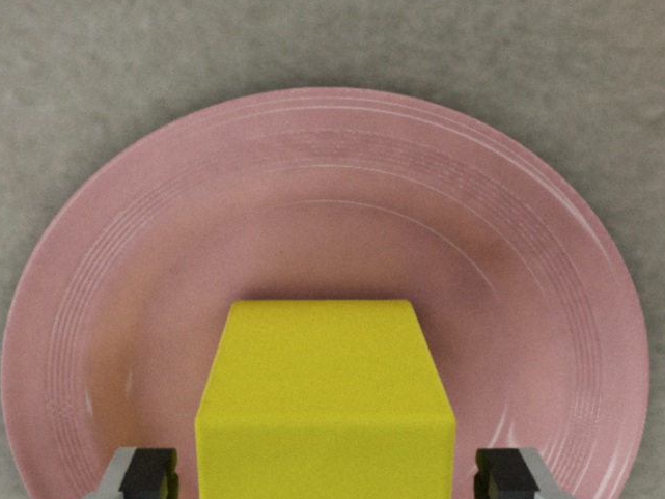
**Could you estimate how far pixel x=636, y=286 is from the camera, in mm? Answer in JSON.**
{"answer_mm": 197}

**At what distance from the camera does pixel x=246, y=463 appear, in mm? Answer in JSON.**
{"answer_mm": 133}

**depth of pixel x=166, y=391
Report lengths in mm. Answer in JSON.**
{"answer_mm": 198}

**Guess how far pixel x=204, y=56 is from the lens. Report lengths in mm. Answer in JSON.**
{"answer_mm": 166}

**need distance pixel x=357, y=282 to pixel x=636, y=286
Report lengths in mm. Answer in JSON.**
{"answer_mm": 95}

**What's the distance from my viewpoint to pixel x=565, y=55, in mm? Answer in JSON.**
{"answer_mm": 170}

